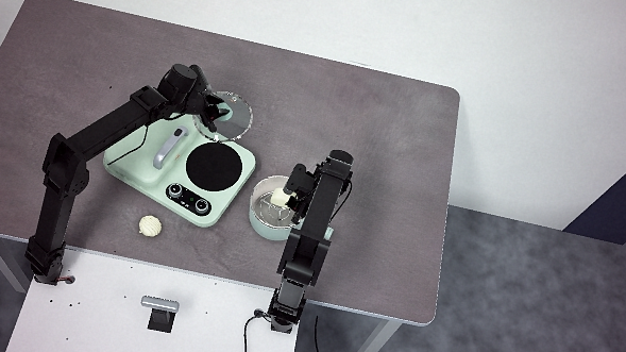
Looking through the camera, pixel (150, 244) is about 1.85 m away.
Measured in 3D, the distance from pixel (171, 132) to pixel (289, 315) is 0.60 m.
Behind pixel (289, 315), at a greater camera distance, sits pixel (439, 194), by 0.31 m.
